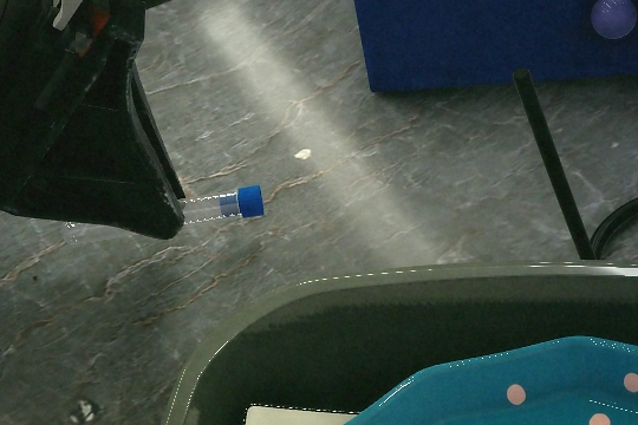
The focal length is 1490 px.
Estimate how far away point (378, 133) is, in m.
0.67
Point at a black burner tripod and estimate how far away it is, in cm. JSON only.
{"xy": [525, 89], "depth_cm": 48.4}
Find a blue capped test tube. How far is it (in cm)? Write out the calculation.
Location: (215, 213)
Edges: (207, 194), (212, 222)
Span in pixels = √((212 − 207)² + (222 − 194)²) = 28 px
Physical span ≈ 1.2 cm
Distance from the camera = focal length × physical span / span in pixels = 1490 × 1.2 / 28 = 63.9 cm
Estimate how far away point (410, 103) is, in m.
0.68
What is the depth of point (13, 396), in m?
0.60
